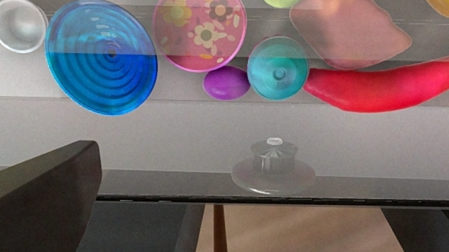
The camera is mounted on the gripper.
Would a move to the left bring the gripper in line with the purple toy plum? yes
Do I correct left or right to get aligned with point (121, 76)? left
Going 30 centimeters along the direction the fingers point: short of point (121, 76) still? no
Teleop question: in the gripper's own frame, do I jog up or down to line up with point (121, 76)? down
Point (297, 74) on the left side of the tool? no
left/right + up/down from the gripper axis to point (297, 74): 1.3 centimeters right and 1.5 centimeters down
